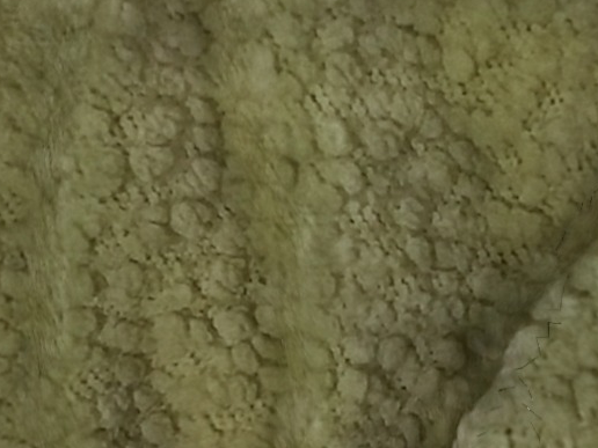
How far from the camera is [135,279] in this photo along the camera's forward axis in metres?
0.332

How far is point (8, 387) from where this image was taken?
0.358 metres

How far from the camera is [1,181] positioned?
0.354 m

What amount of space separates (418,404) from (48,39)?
15.7cm

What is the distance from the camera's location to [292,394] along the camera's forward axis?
333 mm

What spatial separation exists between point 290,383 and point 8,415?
9.3cm

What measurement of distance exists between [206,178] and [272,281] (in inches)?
1.44

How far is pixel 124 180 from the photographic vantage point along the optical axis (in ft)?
1.070

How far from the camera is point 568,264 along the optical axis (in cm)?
30.4

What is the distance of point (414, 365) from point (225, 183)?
7.8 centimetres

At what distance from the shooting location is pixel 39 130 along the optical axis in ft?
1.139

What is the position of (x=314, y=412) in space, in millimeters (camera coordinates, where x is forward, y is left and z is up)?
(319, -5, -53)

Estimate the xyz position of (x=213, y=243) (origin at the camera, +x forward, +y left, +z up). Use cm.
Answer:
(33.6, 2.5, -0.6)

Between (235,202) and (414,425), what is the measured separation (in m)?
0.085

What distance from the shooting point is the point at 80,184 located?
32.7 centimetres

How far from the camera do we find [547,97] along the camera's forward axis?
1.021 feet

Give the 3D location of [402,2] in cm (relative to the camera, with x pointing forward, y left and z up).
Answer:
(32.1, -3.0, 6.5)

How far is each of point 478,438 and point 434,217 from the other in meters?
0.066
